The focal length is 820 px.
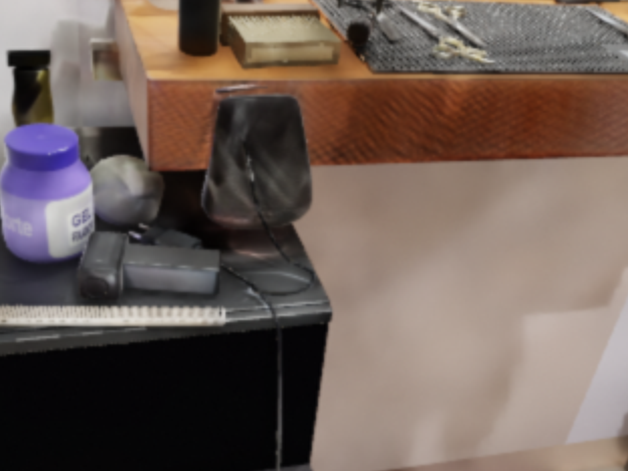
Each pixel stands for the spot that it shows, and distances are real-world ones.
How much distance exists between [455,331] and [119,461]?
0.84 m

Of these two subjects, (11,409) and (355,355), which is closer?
(11,409)

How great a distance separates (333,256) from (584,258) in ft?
1.62

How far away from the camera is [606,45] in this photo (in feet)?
3.33

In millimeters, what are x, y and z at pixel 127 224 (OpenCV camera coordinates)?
(-198, -11, 876)

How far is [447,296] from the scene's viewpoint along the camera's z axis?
1464 millimetres

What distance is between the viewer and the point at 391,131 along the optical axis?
87.5cm

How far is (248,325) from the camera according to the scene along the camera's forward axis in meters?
0.78

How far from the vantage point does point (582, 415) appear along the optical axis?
1.77 m

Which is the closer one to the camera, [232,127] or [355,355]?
[232,127]

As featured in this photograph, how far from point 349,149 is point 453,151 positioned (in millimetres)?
123

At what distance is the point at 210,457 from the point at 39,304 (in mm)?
247

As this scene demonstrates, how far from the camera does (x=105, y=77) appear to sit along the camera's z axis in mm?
1035

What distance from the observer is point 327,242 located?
1323mm

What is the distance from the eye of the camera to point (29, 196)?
0.76 meters

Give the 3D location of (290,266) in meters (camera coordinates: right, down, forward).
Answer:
(-0.024, 0.033, 0.853)

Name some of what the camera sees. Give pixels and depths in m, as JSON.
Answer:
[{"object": "purple lidded jar", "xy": [29, 210], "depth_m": 0.765}, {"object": "cream neck brush", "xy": [254, 43], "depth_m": 0.805}]
